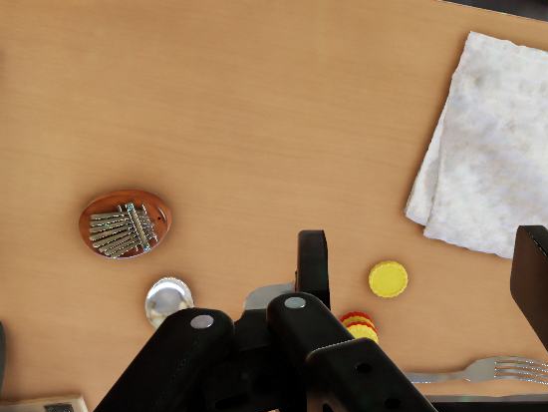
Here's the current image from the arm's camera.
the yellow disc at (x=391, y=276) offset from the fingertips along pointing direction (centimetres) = 28.8
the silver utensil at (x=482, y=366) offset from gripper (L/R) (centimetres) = right: 12.8
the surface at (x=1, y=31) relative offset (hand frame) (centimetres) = left: 24.3 / up: 3.1 / forward: 29.7
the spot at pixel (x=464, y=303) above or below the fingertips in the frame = below
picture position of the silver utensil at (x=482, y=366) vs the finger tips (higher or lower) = lower
